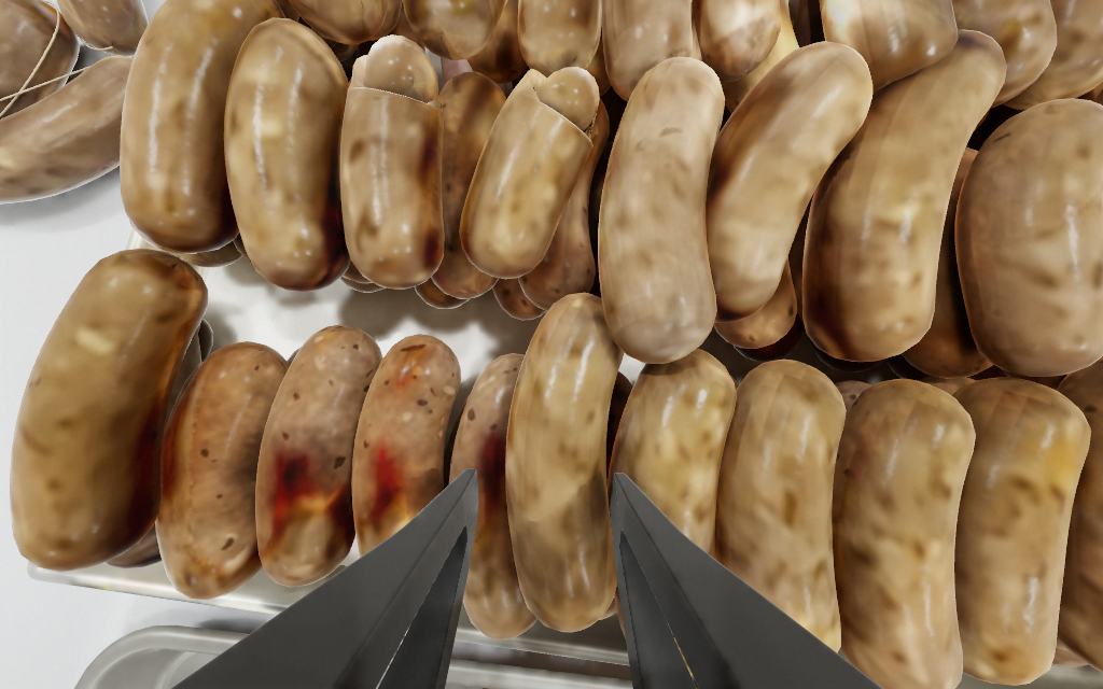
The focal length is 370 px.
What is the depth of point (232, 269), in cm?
19.4
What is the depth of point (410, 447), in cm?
13.1
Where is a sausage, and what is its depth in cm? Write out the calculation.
Location: (573, 399)
Edges: (557, 630), (568, 295)
Apparent span = sqrt((568 - 557)^2 + (630 - 295)^2) = 335 px
Actual span ≈ 9.8 cm
Depth = focal length * actual span / apparent span = 370 * 9.8 / 335 = 10.8 cm
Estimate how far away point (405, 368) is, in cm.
13.3
